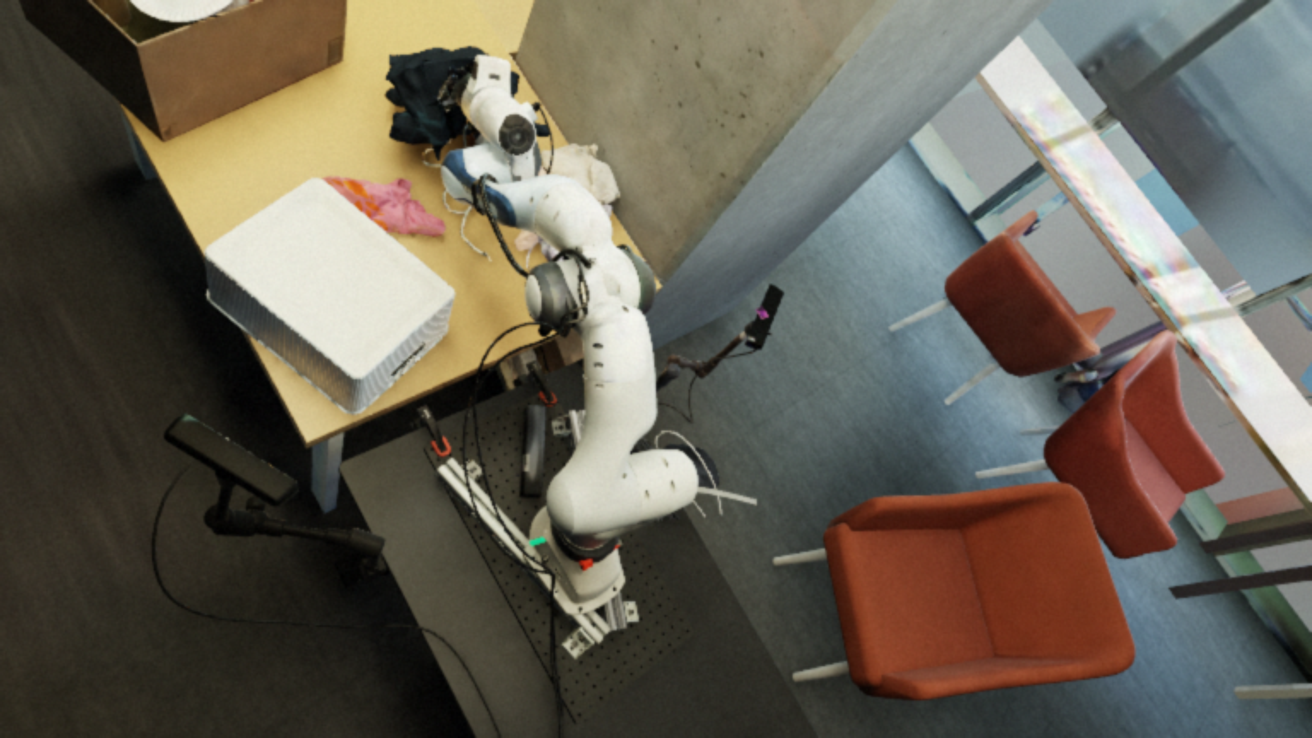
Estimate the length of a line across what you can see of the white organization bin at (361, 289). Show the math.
True size ≈ 31.9 cm
Edges: (273, 353), (379, 227)
Size in pixels = √((379 - 273)² + (353 - 227)²) = 165 px
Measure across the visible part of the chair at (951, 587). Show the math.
True size ≈ 52.9 cm
Edges: (940, 495), (965, 693)
Size in pixels = √((965 - 940)² + (693 - 495)²) = 200 px
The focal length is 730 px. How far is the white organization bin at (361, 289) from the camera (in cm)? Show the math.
Distance from the camera = focal length × true size / size in pixels = 730 × 31.9 / 165 = 141.1 cm
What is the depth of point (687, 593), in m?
1.583
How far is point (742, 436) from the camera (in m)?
2.698
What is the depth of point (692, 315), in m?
2.522
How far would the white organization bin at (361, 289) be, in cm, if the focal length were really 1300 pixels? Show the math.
Distance from the camera = focal length × true size / size in pixels = 1300 × 31.9 / 165 = 251.3 cm
